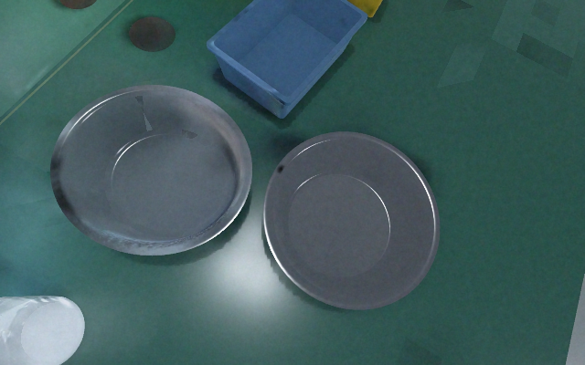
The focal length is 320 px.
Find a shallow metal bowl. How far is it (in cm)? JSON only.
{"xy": [138, 160], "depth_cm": 31.7}
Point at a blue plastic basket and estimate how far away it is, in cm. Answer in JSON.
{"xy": [290, 37], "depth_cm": 38.5}
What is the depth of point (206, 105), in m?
0.290
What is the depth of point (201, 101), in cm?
28.9
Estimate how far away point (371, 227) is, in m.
0.324
